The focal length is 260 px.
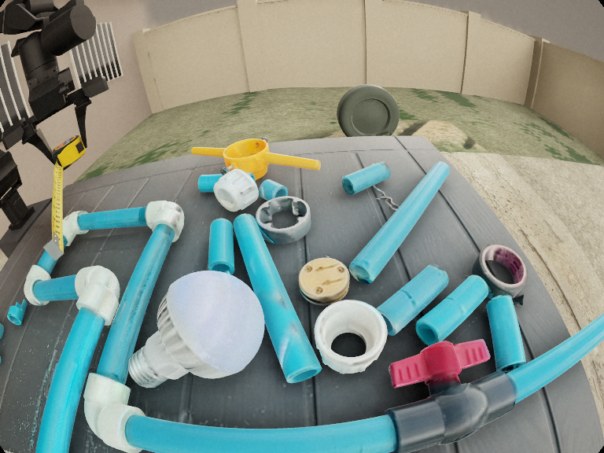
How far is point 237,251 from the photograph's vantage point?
0.222m

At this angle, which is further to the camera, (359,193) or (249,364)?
(359,193)

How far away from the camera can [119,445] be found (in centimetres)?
7.6

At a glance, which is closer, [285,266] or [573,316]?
[285,266]

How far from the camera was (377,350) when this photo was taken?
120 mm

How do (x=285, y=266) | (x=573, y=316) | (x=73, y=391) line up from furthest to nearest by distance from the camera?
1. (x=573, y=316)
2. (x=285, y=266)
3. (x=73, y=391)

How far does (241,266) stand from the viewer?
20.9 cm

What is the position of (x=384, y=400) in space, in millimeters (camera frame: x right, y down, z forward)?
(48, 102, 121)

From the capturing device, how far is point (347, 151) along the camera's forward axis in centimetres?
35.1

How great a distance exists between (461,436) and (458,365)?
0.041 m

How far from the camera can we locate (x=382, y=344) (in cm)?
12.2

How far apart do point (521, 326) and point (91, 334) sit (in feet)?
1.005

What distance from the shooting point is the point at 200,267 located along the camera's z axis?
211mm

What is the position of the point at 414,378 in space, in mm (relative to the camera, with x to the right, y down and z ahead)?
(60, 81, 112)

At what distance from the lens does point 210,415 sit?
12.0 cm

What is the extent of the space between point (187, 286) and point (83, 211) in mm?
263

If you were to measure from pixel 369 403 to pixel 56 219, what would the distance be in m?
0.275
